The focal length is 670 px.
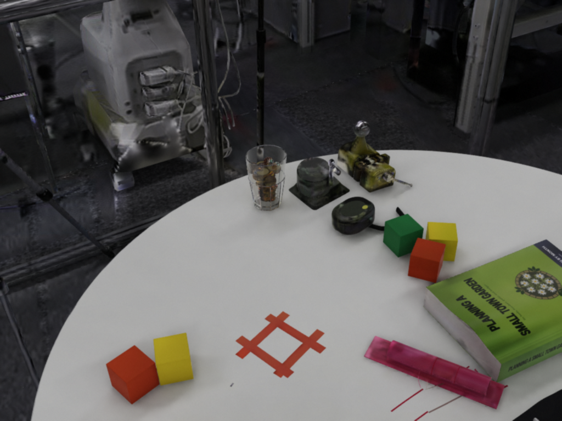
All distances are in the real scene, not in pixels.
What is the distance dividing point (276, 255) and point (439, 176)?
41.6 cm

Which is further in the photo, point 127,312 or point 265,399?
point 127,312

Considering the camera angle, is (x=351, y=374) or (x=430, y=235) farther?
(x=430, y=235)

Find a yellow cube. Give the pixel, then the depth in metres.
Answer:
[176,345], 0.979 metres

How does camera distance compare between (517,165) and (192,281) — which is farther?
(517,165)

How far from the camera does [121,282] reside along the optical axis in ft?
3.808

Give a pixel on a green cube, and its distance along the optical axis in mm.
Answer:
[403, 239], 1172 mm

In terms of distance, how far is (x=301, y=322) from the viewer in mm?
1077

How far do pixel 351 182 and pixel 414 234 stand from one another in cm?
24.5

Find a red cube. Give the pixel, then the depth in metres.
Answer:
[130,377], 0.932 metres

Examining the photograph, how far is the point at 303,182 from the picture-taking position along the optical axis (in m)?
1.320

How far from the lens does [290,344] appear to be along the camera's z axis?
40.92 inches

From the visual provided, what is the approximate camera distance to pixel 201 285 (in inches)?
45.22

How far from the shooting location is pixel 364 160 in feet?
4.496

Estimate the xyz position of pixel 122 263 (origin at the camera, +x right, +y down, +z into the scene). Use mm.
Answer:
(-285, 96, 1198)

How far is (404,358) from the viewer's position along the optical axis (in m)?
0.986

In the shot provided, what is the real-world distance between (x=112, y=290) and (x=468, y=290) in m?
0.595

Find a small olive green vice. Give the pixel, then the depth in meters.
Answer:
(356, 164), 1.365 meters

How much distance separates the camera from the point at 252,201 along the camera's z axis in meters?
1.339

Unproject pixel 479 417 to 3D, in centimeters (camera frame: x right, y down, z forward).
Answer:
(27.6, 28.8, 92.7)

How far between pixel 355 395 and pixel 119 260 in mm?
501

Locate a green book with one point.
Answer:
(496, 312)

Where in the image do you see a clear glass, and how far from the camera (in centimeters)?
(265, 196), 128.2 centimeters
